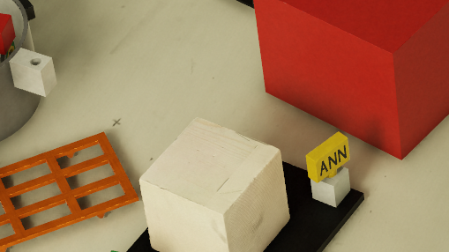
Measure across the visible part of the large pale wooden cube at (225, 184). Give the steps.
Physical size ≈ 11.4 cm
Edges: (140, 184), (284, 184)
Size in the image = 284 − 140 = 144 px
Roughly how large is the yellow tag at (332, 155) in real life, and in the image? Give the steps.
Physical size ≈ 3.9 cm
Edges: (307, 174), (348, 145)
Size in the image = √((348 − 307)² + (174 − 145)²) = 50 px
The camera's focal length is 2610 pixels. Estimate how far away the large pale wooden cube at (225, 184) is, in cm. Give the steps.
Depth = focal length × physical size ÷ size in the image = 2610 × 11.4 ÷ 144 = 206.6 cm
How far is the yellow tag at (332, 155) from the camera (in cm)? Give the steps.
Depth = focal length × physical size ÷ size in the image = 2610 × 3.9 ÷ 50 = 203.6 cm
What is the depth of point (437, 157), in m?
2.091
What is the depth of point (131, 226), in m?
2.076
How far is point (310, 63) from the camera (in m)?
2.098
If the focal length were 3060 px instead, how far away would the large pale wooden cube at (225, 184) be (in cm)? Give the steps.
Depth = focal length × physical size ÷ size in the image = 3060 × 11.4 ÷ 144 = 242.2 cm
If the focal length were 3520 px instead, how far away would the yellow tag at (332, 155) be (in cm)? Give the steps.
Depth = focal length × physical size ÷ size in the image = 3520 × 3.9 ÷ 50 = 274.6 cm
